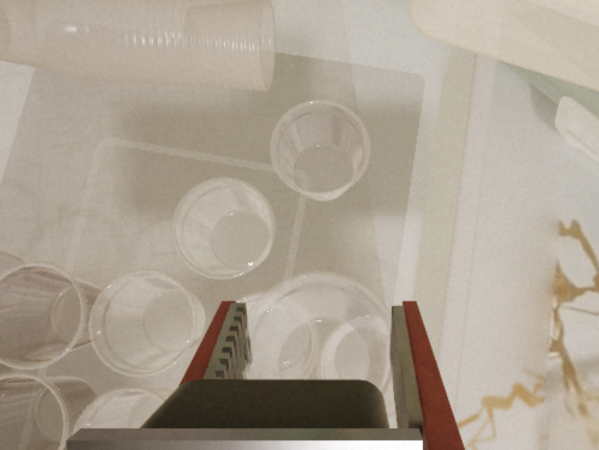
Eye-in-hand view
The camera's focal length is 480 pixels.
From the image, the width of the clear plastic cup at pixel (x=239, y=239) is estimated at 4 cm.
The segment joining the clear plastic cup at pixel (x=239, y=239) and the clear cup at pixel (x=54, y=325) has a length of 10 cm.
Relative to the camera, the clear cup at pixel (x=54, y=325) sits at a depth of 24 cm.
